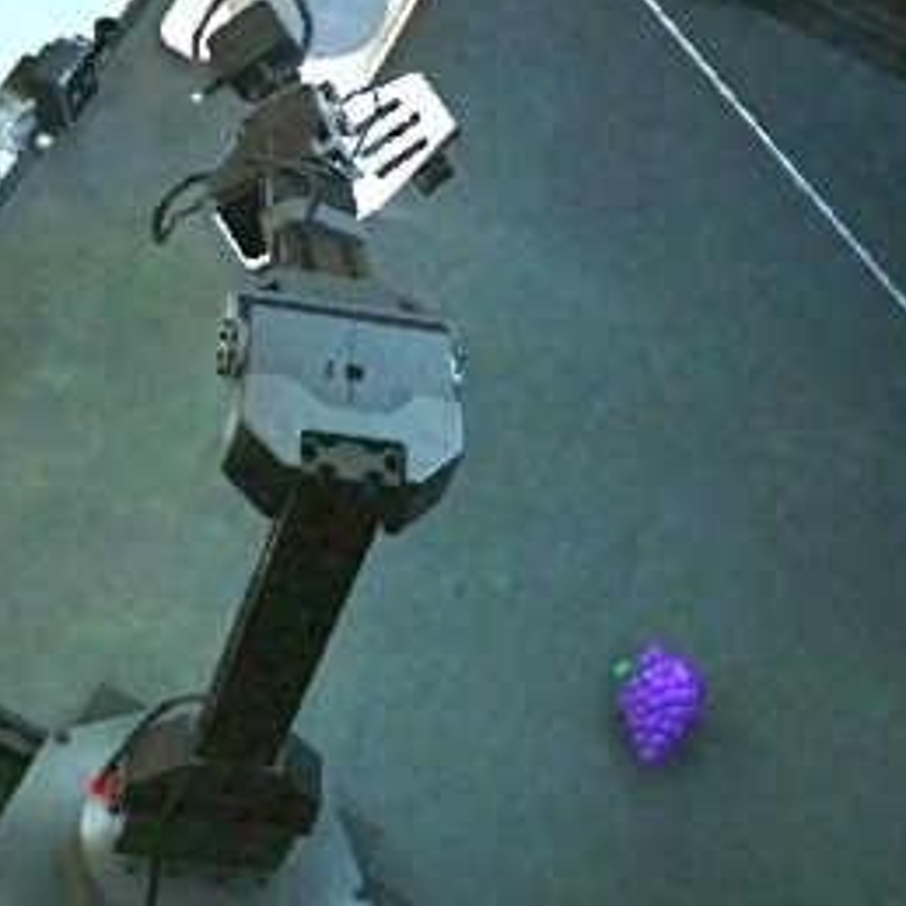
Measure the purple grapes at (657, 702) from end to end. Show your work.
True size ~ 5.2 cm
Edges: (619, 664), (681, 727)
Apparent size = sqrt((681 - 619)**2 + (727 - 664)**2) = 88 px
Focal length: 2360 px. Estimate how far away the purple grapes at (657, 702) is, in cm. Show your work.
Distance from the camera = focal length * true size / apparent size = 2360 * 5.2 / 88 = 139.5 cm
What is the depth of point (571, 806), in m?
1.413
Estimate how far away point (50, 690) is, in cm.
137.9
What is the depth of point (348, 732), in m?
1.407
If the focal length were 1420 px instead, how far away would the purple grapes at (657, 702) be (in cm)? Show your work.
Distance from the camera = focal length * true size / apparent size = 1420 * 5.2 / 88 = 83.9 cm
